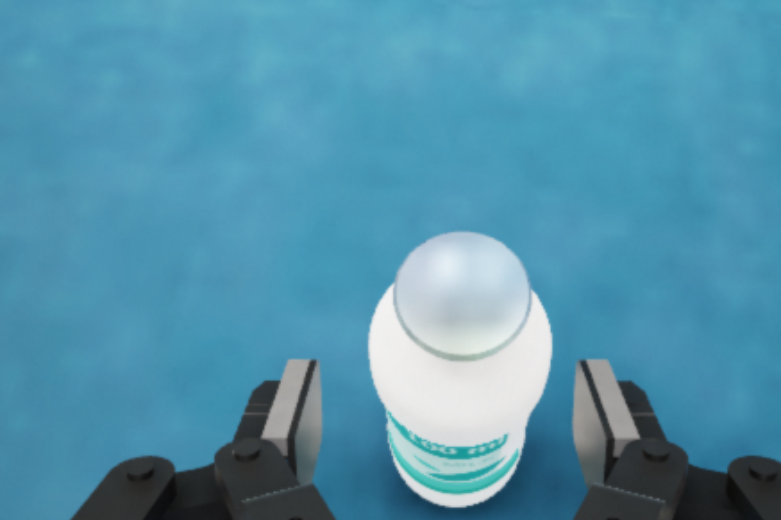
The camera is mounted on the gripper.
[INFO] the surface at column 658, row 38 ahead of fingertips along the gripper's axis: 0.147 m
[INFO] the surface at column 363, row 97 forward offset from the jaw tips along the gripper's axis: 0.131 m
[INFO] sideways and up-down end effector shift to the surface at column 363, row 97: Left 0.028 m / up 0.046 m
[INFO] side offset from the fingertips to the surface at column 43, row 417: Left 0.120 m
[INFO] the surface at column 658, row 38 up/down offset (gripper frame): Up 0.065 m
